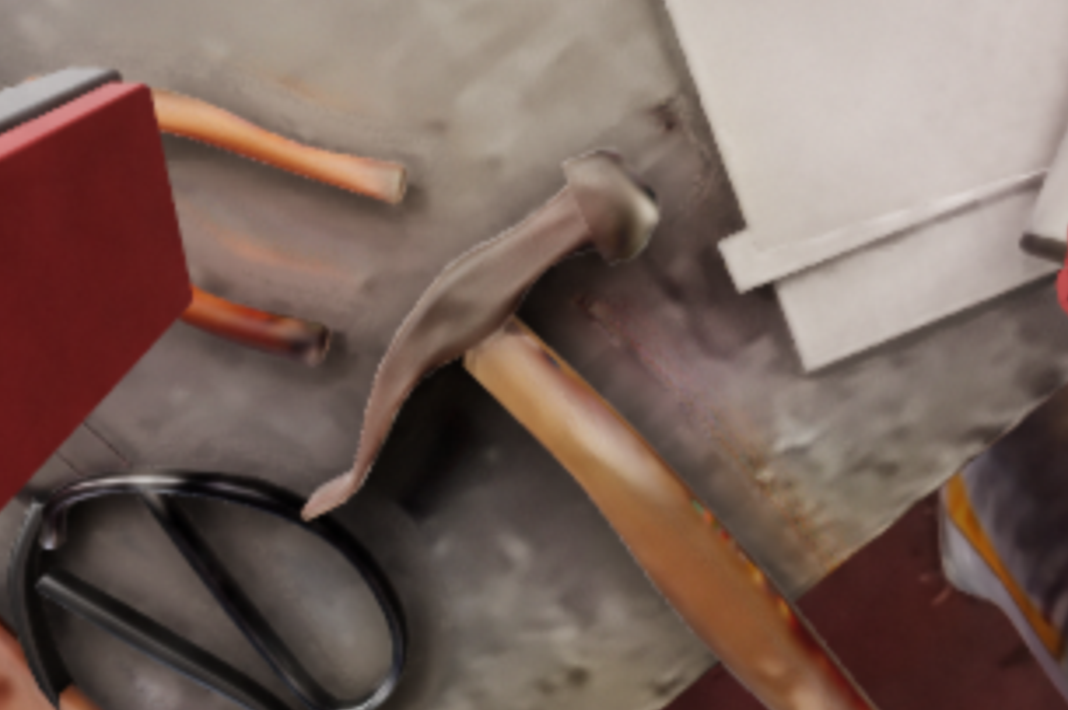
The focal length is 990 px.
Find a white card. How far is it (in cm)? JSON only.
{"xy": [887, 299], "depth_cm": 30.4}
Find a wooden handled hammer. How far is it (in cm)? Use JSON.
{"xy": [477, 281], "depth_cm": 26.6}
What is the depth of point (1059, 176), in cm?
28.5
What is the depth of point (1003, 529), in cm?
98.6
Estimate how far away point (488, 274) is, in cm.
26.7
